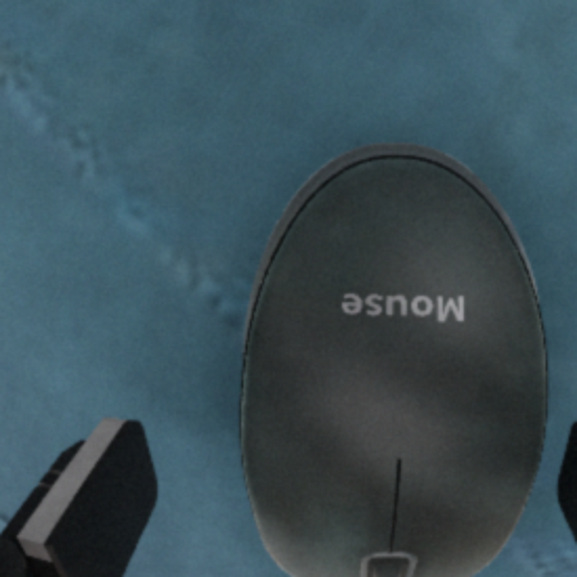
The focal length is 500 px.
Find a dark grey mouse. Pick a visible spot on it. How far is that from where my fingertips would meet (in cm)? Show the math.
Where the fingertips would meet: at (357, 449), depth ≈ 9.8 cm
Dark grey mouse: at (401, 374), depth ≈ 7.9 cm
Forward = object depth - fingertip depth = 7.9 - 9.8 = -1.9 cm
Right of the fingertips ≈ 0.7 cm
Down from the fingertips ≈ -2.0 cm
Distance = sqrt(forward^2 + right^2 + down^2) = sqrt((-1.9)^2 + 0.7^2 + (-2.0)^2) = 2.8 cm
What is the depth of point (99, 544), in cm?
6.6
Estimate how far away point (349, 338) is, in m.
0.080
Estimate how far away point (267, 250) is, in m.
0.095
